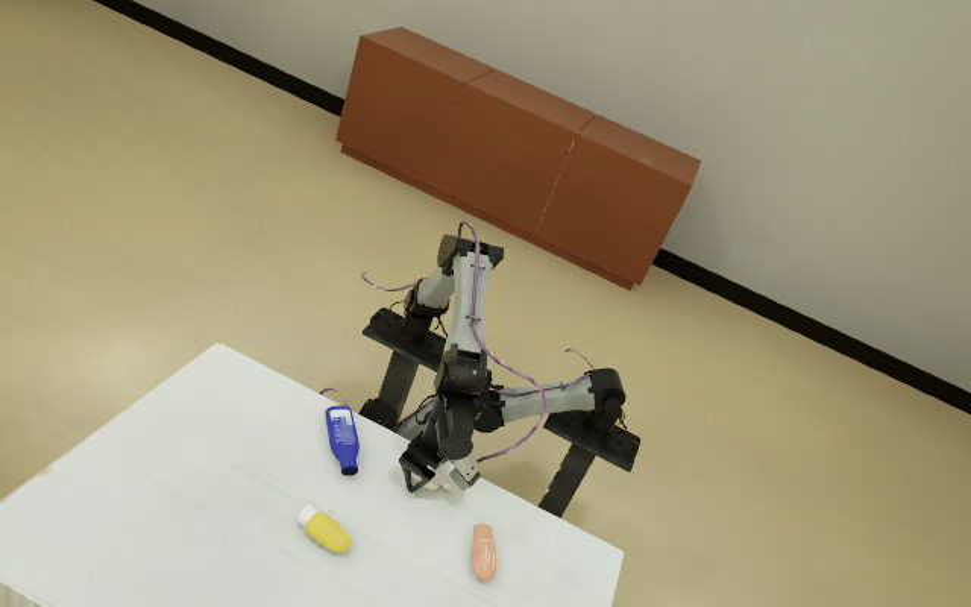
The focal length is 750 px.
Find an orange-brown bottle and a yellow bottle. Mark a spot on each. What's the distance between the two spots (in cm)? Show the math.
Orange-brown bottle: pixel (486, 572), depth ≈ 123.6 cm
Yellow bottle: pixel (336, 534), depth ≈ 119.3 cm
Gap across the image ≈ 25.2 cm
Depth gap = 123.6 - 119.3 = 4.3 cm
Straight-line distance = √(gap across the image² + depth gap²) = √(25.2² + 4.3²) = 25.6 cm
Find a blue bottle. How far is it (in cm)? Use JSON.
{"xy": [342, 446], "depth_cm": 134.8}
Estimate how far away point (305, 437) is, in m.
1.378
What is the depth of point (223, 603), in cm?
106.8
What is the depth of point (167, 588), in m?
1.060
